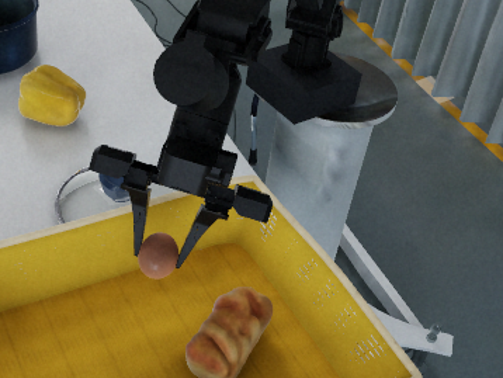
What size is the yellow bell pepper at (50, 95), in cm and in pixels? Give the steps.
True size ~ 9.3 cm
Opposite edges: (19, 85), (84, 106)
Apparent size = sqrt((84 - 19)**2 + (106 - 85)**2) = 68 px
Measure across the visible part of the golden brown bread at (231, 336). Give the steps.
True size ~ 5.6 cm
Opposite edges: (205, 320), (252, 349)
Apparent size = sqrt((252 - 205)**2 + (349 - 320)**2) = 55 px
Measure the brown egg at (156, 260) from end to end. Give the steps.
True size ~ 5.1 cm
Opposite edges: (151, 278), (165, 233)
Apparent size = sqrt((165 - 151)**2 + (278 - 233)**2) = 47 px
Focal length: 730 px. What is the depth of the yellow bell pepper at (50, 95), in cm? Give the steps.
Depth = focal length * true size / apparent size = 730 * 9.3 / 68 = 99.8 cm
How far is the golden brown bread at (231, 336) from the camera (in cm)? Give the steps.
Depth = focal length * true size / apparent size = 730 * 5.6 / 55 = 74.3 cm
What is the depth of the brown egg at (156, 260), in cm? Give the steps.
Depth = focal length * true size / apparent size = 730 * 5.1 / 47 = 79.2 cm
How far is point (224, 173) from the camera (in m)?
0.680
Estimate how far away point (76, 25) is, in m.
1.268
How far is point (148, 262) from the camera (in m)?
0.738
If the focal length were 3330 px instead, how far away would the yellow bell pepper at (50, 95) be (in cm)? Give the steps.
Depth = focal length * true size / apparent size = 3330 * 9.3 / 68 = 455.4 cm
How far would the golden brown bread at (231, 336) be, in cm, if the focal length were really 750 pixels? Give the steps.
Depth = focal length * true size / apparent size = 750 * 5.6 / 55 = 76.4 cm
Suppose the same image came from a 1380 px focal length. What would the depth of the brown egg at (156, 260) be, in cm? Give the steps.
Depth = focal length * true size / apparent size = 1380 * 5.1 / 47 = 149.7 cm
